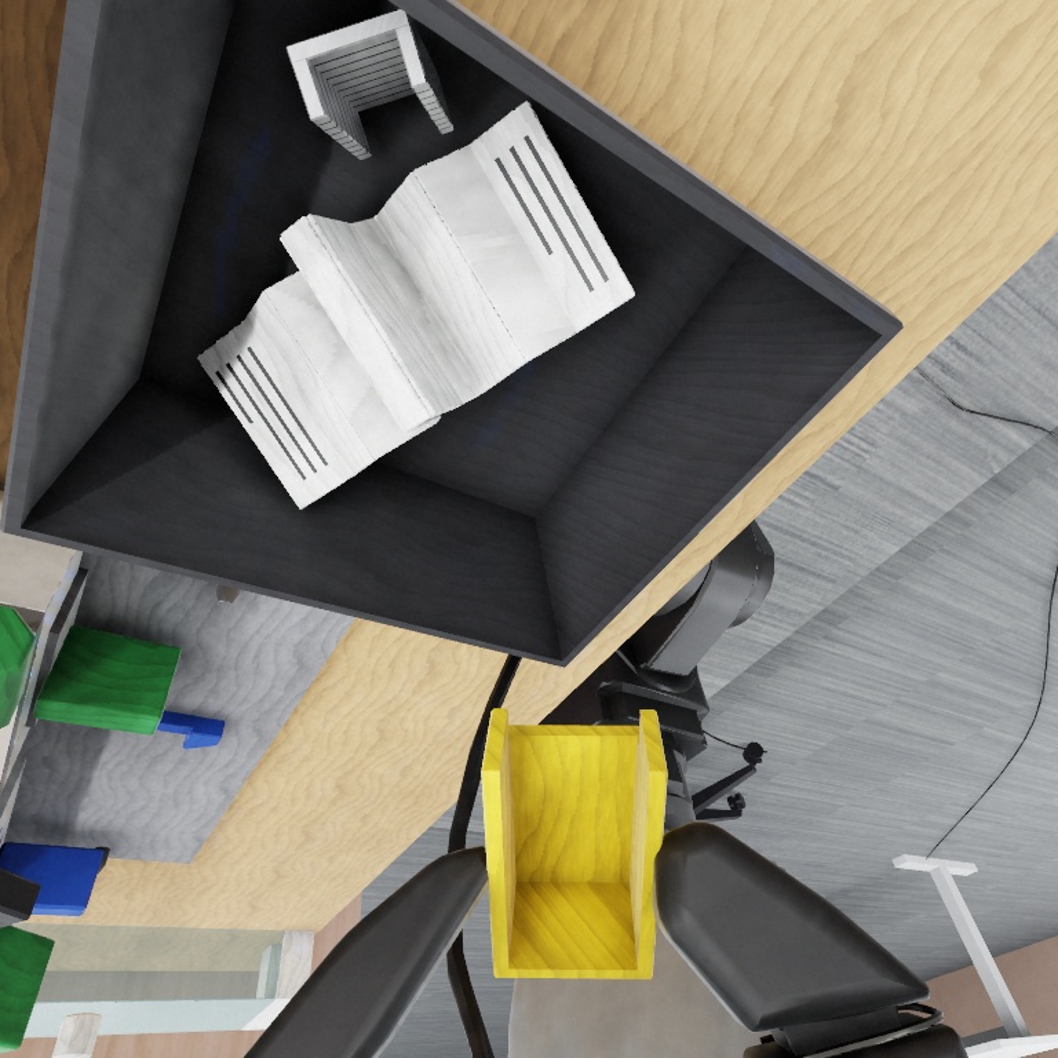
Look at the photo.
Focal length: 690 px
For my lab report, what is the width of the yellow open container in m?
0.03
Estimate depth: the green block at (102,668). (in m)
0.25
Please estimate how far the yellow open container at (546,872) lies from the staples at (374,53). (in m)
0.16
